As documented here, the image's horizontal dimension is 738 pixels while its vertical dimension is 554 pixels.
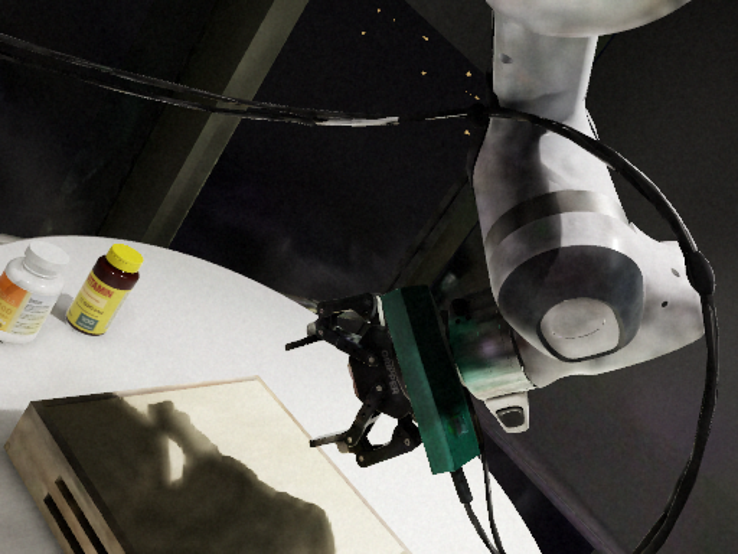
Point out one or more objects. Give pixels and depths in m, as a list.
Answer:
- yellow bottle (113,289): 0.693 m
- white cylinder (41,251): 0.605 m

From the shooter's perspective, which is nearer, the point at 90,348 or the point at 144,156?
the point at 90,348

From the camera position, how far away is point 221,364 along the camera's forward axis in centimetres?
84.5

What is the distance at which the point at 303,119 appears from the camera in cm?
46.5

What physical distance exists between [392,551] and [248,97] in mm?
838

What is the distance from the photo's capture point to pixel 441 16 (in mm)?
1367

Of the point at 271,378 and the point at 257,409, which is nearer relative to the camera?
the point at 257,409

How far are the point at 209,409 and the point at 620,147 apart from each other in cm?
130.1

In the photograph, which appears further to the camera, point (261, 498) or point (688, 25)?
point (688, 25)

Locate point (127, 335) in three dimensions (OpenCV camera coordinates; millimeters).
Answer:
(-309, 75, 765)

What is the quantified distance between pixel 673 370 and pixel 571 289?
1194mm

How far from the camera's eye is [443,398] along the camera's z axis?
42.3cm

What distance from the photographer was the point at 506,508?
40.12 inches

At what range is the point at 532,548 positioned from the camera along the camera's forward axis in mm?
955

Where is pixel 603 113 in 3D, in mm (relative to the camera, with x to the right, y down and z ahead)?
(621, -434, 1583)

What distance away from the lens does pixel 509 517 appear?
3.275 feet

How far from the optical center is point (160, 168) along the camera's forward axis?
118.0 centimetres

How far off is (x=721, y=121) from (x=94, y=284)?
4.587 ft
